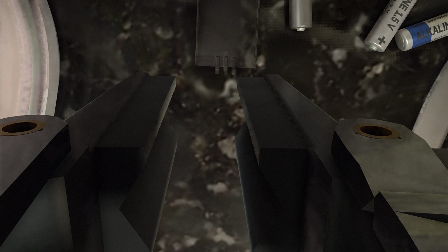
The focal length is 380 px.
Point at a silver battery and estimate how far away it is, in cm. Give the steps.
Pixel: (296, 18)
Opposite edges: (289, 15), (311, 15)
Apparent size = 311 - 289 = 22 px
True size ≈ 1.0 cm
Depth = focal length × true size / apparent size = 380 × 1.0 / 22 = 17.3 cm
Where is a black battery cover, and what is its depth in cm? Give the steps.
Pixel: (225, 33)
Opposite edges: (196, 35), (257, 37)
Apparent size = √((257 - 196)² + (37 - 35)²) = 61 px
True size ≈ 2.9 cm
Depth = focal length × true size / apparent size = 380 × 2.9 / 61 = 18.1 cm
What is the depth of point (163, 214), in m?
0.195
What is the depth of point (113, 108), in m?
0.073
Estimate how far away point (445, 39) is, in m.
0.183
